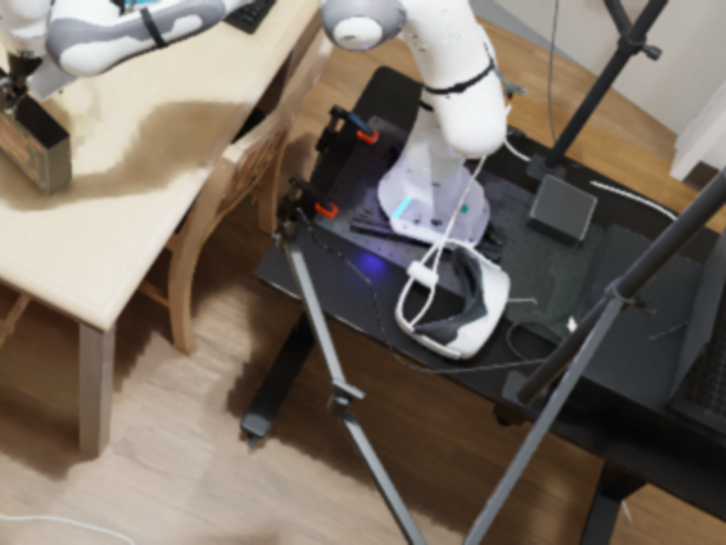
**Need depth of the small computer near 566,209 from the camera. [m]**
The small computer near 566,209 sits about 2.09 meters away.

**The wooden chair near 265,159 — depth (m)?**
Looks like 2.18 meters.

**Which one is more in the foreground, point 229,487 or the headset near 475,275?**
The headset near 475,275, I think.

**Please report how much more distance separates the camera from point 284,305 than from point 666,451. [m]**
Roughly 0.80 meters farther from the camera.

